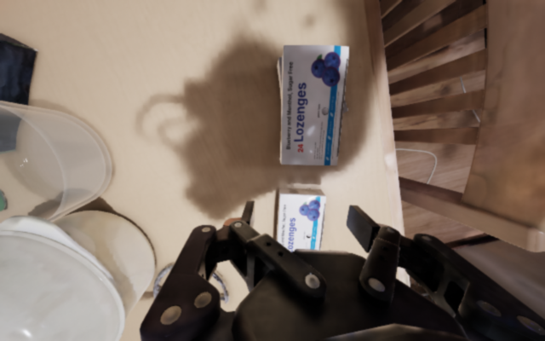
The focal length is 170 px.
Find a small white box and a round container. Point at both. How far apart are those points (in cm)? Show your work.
Small white box: pixel (312, 130), depth ≈ 18.3 cm
Round container: pixel (129, 269), depth ≈ 23.7 cm
Offset across the image ≈ 30.4 cm
Depth offset = 23.7 − 18.3 = 5.4 cm
Distance = √(offset across the image² + depth offset²) = √(30.4² + 5.4²) = 30.9 cm
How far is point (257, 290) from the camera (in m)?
0.07
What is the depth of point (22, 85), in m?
0.23
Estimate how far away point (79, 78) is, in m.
0.23
